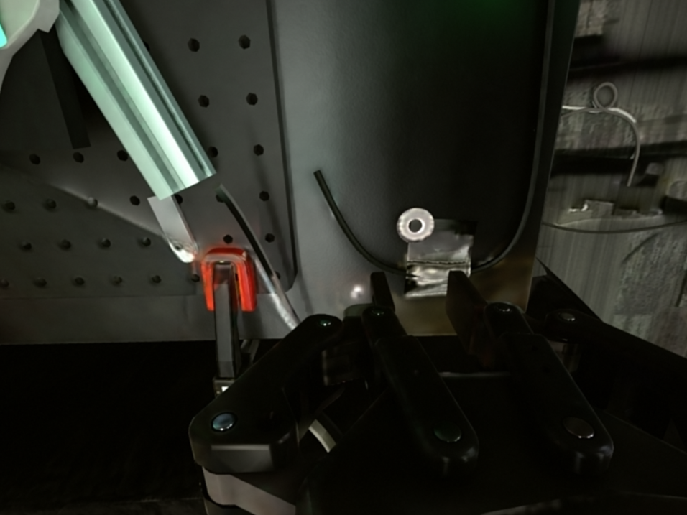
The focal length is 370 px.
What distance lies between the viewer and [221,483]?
78mm

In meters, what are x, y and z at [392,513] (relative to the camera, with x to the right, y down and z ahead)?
(0.008, 0.044, 0.062)

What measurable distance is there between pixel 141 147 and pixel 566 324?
0.631 feet

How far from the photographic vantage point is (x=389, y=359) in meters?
0.094

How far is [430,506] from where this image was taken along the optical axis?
63mm

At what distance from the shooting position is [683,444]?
8.2cm

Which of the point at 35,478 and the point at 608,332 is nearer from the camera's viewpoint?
the point at 608,332

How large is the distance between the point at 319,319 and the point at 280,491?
56mm

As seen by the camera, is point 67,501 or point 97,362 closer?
point 67,501

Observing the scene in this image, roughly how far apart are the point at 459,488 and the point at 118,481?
342mm

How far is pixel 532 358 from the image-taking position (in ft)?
0.301

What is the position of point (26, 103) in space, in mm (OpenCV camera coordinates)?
(-138, -67, 160)

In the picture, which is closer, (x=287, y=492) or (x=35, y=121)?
(x=287, y=492)

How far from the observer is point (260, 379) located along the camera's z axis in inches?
3.68

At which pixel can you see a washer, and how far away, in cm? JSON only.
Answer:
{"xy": [401, 225], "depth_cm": 22.5}

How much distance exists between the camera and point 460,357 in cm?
38.6

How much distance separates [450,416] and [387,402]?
1.8cm

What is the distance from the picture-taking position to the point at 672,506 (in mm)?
36
